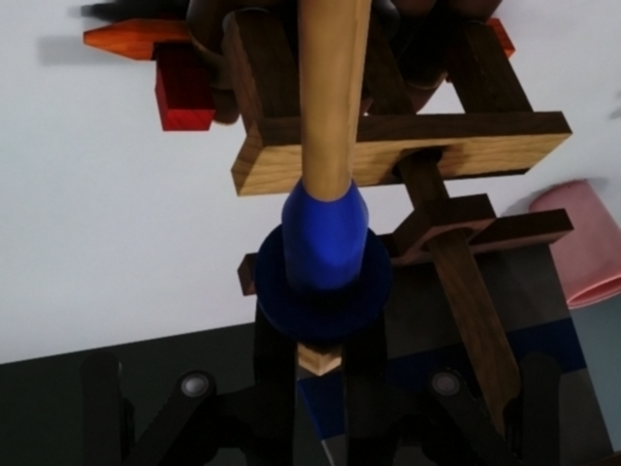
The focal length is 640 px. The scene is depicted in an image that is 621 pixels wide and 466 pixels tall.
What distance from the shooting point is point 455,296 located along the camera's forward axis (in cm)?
19.0

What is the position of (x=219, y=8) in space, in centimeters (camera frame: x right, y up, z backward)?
(-2.9, 7.2, -20.5)

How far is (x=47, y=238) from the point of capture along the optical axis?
13.59 inches

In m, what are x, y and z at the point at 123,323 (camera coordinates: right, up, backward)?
(-0.143, -0.069, -0.488)

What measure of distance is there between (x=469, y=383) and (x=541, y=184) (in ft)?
1.070

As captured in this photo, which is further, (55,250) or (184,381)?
(55,250)

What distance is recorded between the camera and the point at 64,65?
0.787ft

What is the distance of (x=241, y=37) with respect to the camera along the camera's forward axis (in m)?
0.197

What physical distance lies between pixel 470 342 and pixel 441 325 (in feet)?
0.078

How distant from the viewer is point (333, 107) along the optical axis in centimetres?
6.0

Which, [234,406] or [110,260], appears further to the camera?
[110,260]

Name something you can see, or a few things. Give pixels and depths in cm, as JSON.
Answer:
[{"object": "wedge", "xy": [184, 94], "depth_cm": 21.0}, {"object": "peg", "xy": [144, 35], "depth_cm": 21.6}, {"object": "oar", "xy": [306, 295], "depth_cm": 10.0}, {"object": "wooden bracket", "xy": [495, 139], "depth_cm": 21.1}]

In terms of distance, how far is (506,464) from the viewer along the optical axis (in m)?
0.105

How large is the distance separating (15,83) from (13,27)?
2.8cm

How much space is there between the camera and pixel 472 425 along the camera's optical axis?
0.110 metres

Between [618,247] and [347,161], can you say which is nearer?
[347,161]

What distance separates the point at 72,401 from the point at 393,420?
104.5cm

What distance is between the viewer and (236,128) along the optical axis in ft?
1.010
